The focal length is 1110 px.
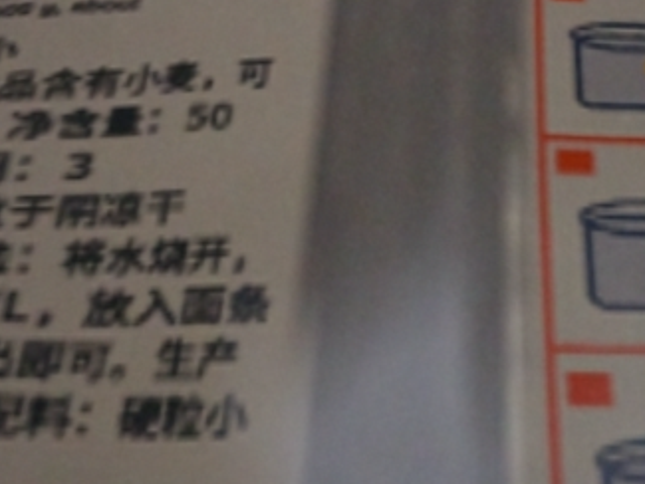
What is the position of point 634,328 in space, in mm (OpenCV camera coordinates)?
(17, 5, 61)

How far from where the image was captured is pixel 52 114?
7.4 cm

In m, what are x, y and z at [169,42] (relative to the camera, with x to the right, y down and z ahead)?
(-0.010, -0.013, 0.076)

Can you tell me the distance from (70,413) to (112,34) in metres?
0.03

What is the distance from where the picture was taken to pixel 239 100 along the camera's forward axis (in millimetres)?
72

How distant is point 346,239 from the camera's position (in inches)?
2.54

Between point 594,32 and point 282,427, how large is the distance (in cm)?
3.5

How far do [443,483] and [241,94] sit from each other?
1.15 inches

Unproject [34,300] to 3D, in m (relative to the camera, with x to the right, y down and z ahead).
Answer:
(-0.017, 0.003, 0.066)

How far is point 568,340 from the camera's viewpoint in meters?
0.06

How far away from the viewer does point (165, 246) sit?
0.07 metres

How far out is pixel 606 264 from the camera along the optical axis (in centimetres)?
6.3

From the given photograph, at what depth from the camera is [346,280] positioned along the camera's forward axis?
63 mm

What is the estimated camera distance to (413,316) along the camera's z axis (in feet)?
0.20

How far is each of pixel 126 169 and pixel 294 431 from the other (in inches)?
0.85

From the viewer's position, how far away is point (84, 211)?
0.228ft
